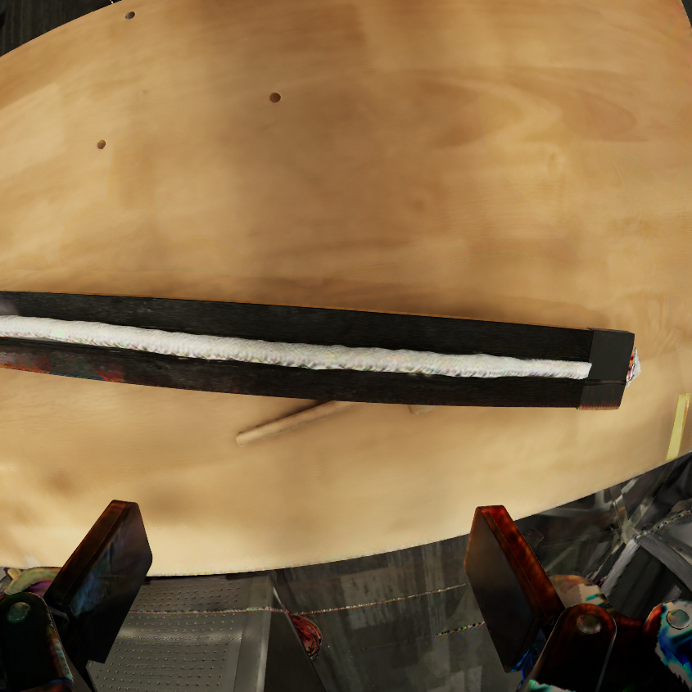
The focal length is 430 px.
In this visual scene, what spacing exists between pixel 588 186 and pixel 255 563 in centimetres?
50.3

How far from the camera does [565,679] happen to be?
4.5cm

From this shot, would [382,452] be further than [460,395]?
Yes

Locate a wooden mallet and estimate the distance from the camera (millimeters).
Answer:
[315,413], 356 millimeters

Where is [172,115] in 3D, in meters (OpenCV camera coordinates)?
(-0.145, -0.195, 0.305)

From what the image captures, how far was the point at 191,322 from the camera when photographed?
0.951 feet

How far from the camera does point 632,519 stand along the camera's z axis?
1.170 meters

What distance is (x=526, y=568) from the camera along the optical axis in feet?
0.245

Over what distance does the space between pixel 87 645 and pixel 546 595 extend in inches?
3.61

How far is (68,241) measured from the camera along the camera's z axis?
0.322 meters

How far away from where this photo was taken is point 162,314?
0.941 feet

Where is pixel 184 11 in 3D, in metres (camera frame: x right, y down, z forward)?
(-0.141, -0.299, 0.281)

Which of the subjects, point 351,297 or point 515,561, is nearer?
point 515,561

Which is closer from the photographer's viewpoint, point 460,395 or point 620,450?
point 460,395

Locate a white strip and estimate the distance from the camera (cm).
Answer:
(494,368), 30.6 cm

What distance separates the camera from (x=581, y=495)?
41.9 cm

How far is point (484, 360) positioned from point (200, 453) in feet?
0.861

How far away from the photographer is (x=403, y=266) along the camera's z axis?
349 millimetres

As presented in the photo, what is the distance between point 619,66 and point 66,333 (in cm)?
56.9
